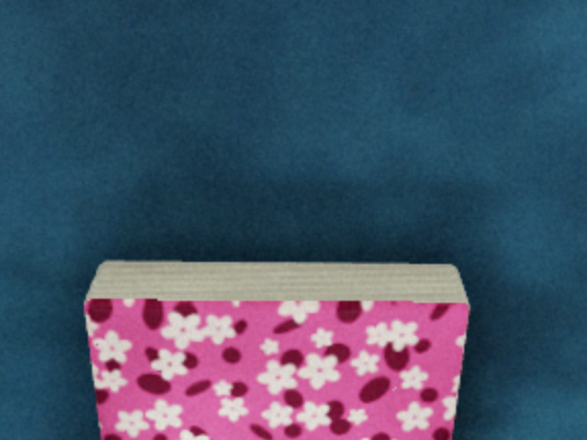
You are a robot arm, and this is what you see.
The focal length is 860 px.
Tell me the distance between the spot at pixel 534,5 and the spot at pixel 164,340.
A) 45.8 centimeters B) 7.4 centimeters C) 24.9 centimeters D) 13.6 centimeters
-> B
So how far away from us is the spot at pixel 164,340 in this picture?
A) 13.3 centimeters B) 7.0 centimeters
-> A
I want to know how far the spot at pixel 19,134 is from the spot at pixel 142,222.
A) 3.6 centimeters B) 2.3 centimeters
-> B
